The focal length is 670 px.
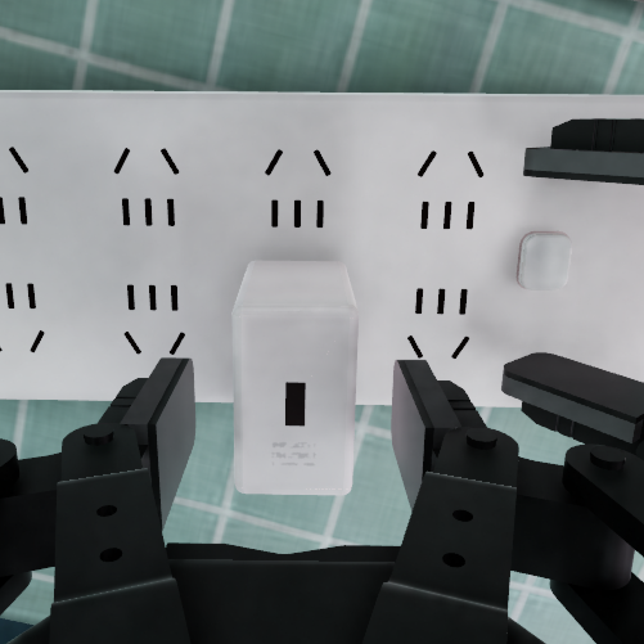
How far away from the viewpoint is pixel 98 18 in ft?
0.634

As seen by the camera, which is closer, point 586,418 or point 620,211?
point 586,418

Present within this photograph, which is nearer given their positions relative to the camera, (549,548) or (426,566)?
(426,566)

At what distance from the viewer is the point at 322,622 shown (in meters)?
0.074

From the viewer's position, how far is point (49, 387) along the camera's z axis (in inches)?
7.90

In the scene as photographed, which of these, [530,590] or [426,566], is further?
[530,590]

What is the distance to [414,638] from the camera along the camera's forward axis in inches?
2.41

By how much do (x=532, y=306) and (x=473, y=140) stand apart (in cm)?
5.1

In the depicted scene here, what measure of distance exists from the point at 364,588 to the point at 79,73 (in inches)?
7.00

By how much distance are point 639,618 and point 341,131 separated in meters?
0.130

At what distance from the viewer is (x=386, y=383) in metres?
0.203

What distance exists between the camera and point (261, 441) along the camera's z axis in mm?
155

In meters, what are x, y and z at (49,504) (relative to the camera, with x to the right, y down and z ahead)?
(-0.044, 0.029, 0.105)

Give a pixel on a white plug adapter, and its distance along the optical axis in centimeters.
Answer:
[297, 359], 14.9 centimeters

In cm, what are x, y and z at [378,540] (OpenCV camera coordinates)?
(2.1, 8.1, 25.1)

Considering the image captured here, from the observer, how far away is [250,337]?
0.482ft

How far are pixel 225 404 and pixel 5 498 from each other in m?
0.131

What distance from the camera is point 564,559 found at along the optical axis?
0.355 feet
